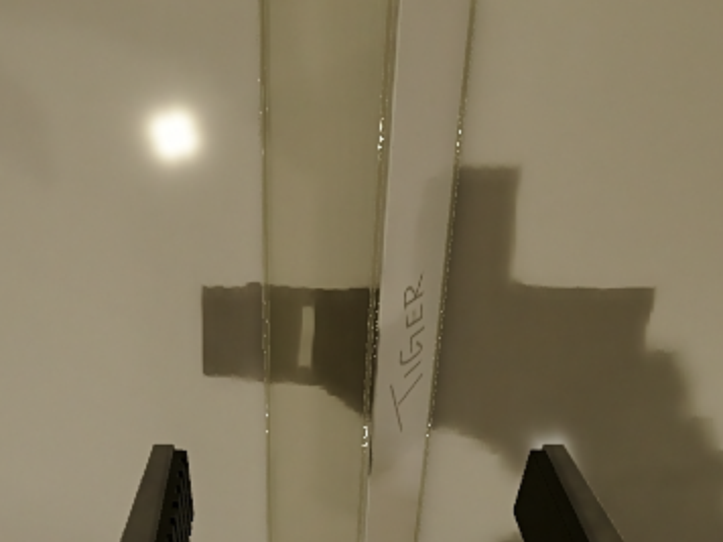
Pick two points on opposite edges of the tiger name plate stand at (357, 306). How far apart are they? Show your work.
Actual size: about 6.1 cm
Edges: (264, 306), (444, 306)
Apparent size = 444 - 264 = 180 px
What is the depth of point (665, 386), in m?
0.241
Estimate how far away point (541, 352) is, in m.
0.235
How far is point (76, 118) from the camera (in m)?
0.202
